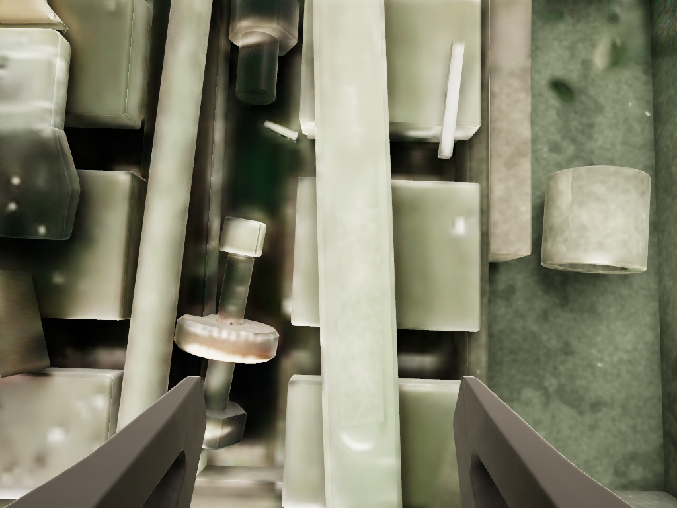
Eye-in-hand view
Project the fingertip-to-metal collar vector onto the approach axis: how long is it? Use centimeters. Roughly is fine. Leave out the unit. 7
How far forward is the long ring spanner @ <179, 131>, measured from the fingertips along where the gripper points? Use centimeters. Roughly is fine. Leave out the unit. 7
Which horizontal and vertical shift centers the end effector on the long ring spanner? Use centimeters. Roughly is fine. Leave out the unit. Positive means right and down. -5, -4
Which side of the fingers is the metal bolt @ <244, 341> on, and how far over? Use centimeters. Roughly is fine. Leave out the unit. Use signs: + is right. -3
